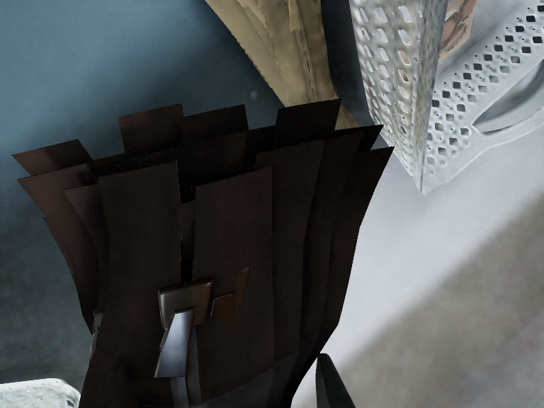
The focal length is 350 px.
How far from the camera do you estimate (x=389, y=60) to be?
0.567 feet

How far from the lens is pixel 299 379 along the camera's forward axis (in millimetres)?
119

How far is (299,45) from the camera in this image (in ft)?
0.519

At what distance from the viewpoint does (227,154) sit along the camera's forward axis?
7.9 cm

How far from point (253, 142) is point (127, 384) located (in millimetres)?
63

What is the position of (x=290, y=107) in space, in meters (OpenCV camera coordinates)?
(0.004, -0.022, 0.079)

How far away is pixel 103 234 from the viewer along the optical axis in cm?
7.9

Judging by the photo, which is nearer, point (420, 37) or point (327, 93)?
point (420, 37)

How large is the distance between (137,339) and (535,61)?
1.176 ft

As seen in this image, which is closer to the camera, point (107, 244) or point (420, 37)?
point (107, 244)

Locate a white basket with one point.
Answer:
[376,34]

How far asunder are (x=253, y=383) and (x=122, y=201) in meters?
0.056

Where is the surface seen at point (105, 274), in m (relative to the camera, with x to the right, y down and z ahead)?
(-0.039, 0.017, 0.084)

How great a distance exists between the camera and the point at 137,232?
71 millimetres

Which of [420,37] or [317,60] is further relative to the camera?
[317,60]

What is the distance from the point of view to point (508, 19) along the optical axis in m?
0.300

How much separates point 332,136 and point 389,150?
0.048ft

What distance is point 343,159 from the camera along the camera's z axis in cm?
8.3
